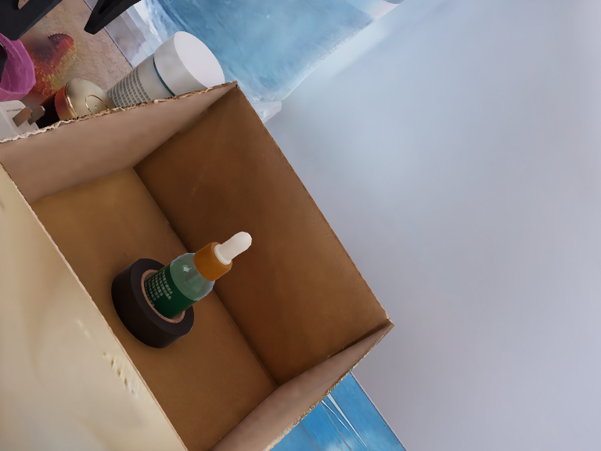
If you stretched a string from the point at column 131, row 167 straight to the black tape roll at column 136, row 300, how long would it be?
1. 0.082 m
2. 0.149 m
2
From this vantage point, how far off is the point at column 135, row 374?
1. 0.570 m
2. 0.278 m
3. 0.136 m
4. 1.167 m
1
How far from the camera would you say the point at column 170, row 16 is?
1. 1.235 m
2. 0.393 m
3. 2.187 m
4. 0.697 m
1
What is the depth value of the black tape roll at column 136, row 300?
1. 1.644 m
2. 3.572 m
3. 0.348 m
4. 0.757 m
4
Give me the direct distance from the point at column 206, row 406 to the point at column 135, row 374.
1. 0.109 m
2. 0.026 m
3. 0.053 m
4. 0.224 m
4
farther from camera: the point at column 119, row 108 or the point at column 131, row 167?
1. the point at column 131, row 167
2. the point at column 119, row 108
1
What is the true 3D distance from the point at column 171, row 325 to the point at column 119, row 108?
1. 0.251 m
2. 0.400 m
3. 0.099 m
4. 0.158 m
4
